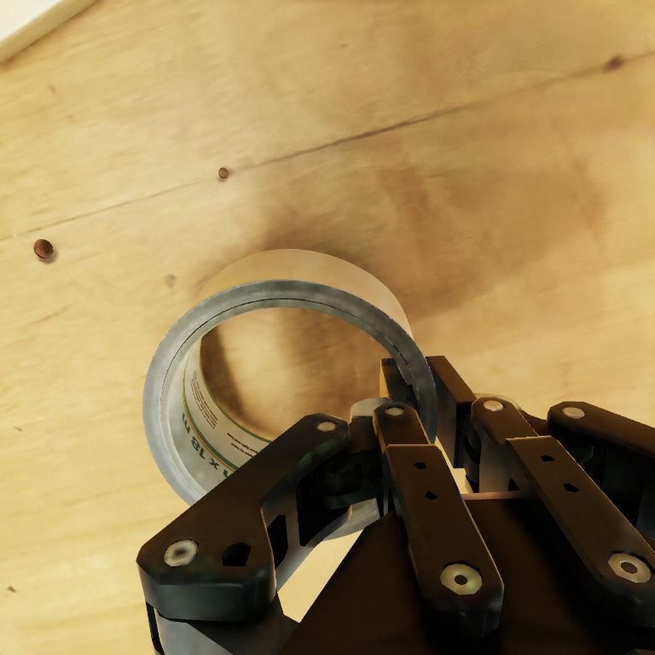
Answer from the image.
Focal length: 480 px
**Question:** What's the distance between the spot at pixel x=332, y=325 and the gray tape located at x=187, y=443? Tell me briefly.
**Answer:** About 74 millimeters, straight-line.

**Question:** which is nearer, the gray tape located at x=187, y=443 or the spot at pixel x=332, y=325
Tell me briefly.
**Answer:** The gray tape located at x=187, y=443 is the nearer one.

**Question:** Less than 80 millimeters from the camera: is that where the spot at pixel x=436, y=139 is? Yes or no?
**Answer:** no

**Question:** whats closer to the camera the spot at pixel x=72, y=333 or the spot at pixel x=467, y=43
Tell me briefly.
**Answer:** The spot at pixel x=467, y=43.

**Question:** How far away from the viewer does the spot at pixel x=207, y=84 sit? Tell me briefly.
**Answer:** Maybe 169 millimeters.

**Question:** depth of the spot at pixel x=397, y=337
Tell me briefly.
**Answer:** Close to 138 millimeters.

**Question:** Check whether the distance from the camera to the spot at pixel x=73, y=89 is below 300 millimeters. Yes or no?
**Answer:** yes

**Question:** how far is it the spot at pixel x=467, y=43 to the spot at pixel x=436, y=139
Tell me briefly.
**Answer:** Roughly 32 millimeters.

